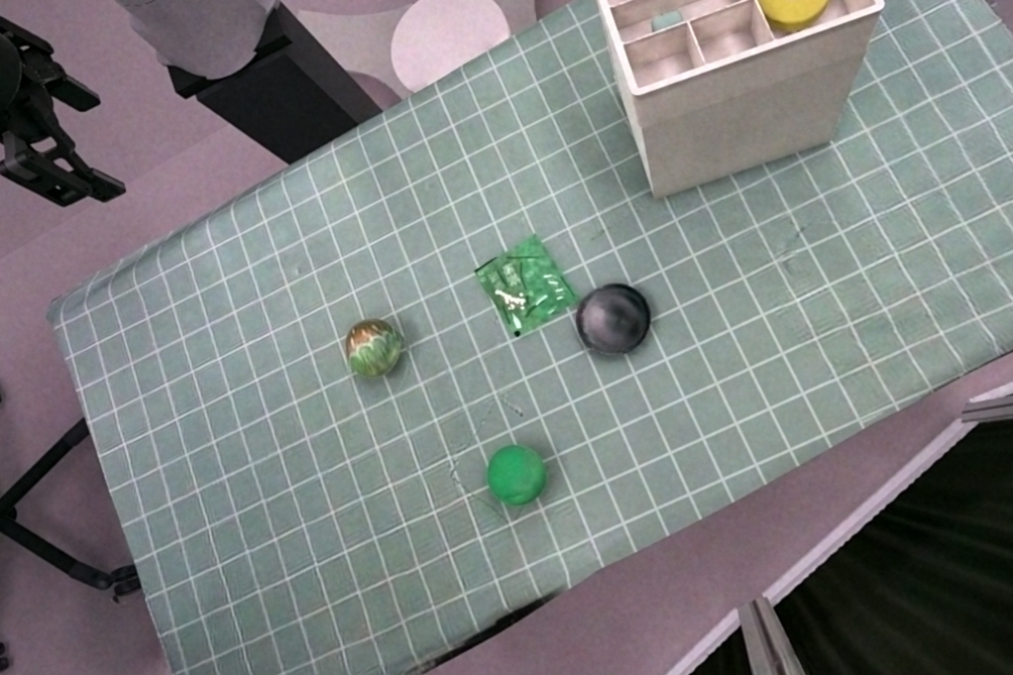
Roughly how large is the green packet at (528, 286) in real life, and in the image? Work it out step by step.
Actual size ≈ 9.9 cm
Edge pixels: (505, 251), (548, 318)
Size in pixels = √((548 − 505)² + (318 − 251)²) = 80 px
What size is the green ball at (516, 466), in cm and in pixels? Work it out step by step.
Actual size ≈ 6.3 cm
Edge pixels: (516, 445), (516, 505)
Size in pixels = 505 − 445 = 60 px
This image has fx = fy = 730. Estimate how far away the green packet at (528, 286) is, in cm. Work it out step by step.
Distance from the camera = focal length × actual size ÷ size in pixels = 730 × 9.9 ÷ 80 = 90.3 cm
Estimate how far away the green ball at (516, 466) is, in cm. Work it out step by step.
Distance from the camera = focal length × actual size ÷ size in pixels = 730 × 6.3 ÷ 60 = 76.7 cm
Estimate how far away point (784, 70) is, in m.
0.631
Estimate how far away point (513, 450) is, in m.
0.776
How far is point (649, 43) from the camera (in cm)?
63.7
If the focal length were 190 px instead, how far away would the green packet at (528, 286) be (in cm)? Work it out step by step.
Distance from the camera = focal length × actual size ÷ size in pixels = 190 × 9.9 ÷ 80 = 23.5 cm
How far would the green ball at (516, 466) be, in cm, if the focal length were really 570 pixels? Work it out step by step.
Distance from the camera = focal length × actual size ÷ size in pixels = 570 × 6.3 ÷ 60 = 59.9 cm
